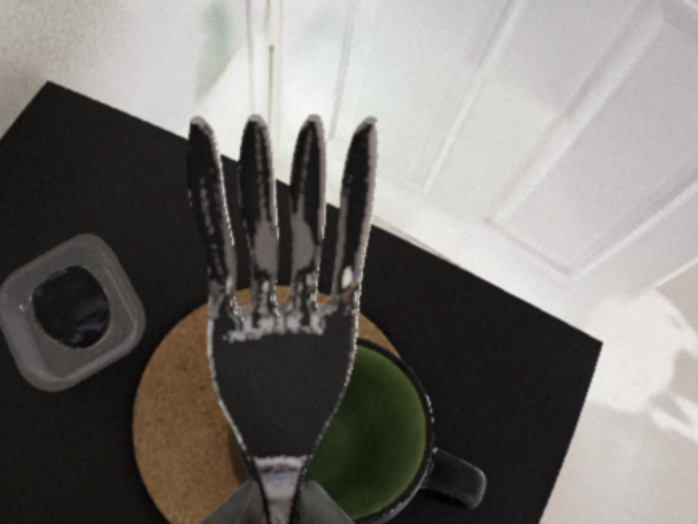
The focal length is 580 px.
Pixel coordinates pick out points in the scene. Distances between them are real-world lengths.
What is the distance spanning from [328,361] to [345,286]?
1.5 centimetres

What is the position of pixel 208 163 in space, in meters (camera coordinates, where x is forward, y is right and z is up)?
(0.053, -0.013, 0.009)

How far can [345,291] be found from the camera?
80 mm

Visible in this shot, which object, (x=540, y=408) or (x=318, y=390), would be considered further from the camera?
(x=540, y=408)

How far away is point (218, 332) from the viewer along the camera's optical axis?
83mm

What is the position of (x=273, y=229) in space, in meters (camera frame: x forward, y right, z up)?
(0.067, -0.009, 0.004)

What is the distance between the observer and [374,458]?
13.32 inches

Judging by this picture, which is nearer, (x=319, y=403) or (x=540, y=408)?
(x=319, y=403)

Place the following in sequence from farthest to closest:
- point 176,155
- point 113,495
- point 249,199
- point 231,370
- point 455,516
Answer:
point 176,155 → point 455,516 → point 113,495 → point 231,370 → point 249,199

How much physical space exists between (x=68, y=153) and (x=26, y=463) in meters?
0.236

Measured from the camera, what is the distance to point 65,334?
0.316 metres

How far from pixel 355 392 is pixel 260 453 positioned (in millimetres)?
261

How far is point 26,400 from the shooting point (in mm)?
340

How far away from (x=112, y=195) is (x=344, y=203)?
0.385 m

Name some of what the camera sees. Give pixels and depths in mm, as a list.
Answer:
- silver fork (268,381): 87 mm

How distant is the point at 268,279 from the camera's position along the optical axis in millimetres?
77

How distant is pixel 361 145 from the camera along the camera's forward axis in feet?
0.169

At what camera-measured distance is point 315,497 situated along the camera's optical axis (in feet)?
0.295
